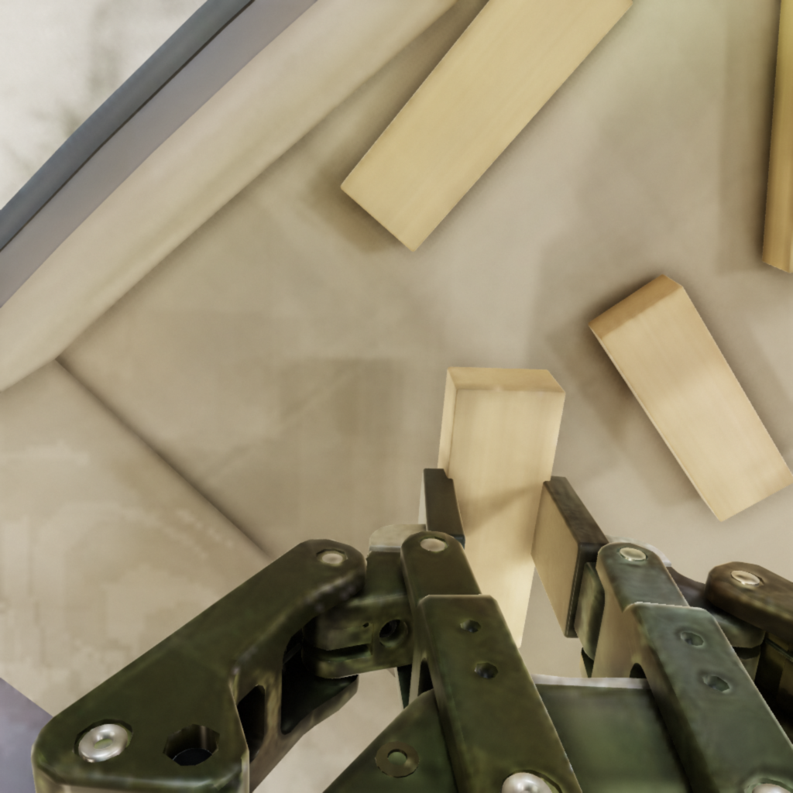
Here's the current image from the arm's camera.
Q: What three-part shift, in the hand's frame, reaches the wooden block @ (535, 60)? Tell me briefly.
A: Looks like 0.9 centimeters right, 10.7 centimeters up and 2.0 centimeters forward.
